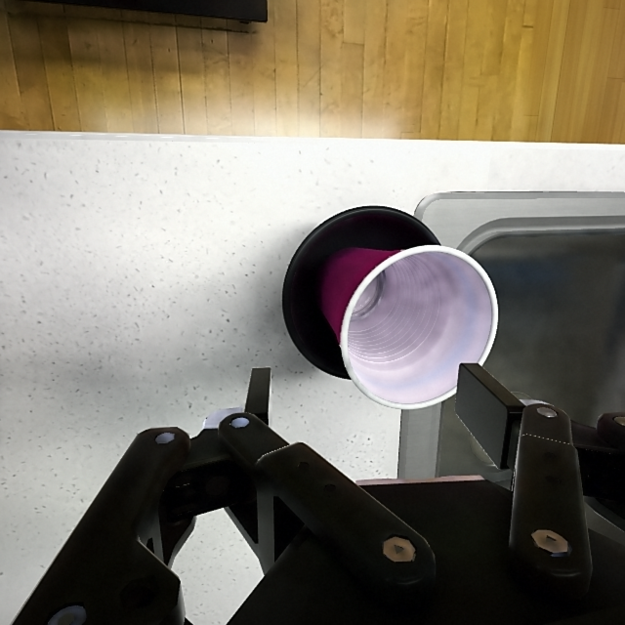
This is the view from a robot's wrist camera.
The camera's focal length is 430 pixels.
Taking the surface at (30, 347) as the reference, how far behind it is the surface at (504, 321) in depth, in millimeters?
249
What's the 3D distance the pink cup at (417, 321) to the surface at (52, 122), in millimeters?
1063
What's the z-distance of the pink cup at (417, 321) from the camera, in millimeters?
298
The surface at (556, 252) vs the surface at (260, 193): is the first one farther from the camera? True or false?
true
How far away does the surface at (52, 122) sit from the point where this was shot, in millimeters?
991
What depth would a depth sensor at the camera report for the surface at (193, 75), in millimeters?
1035
In the actual world, the surface at (260, 193) is how far from the surface at (30, 347), in millimeters?
199
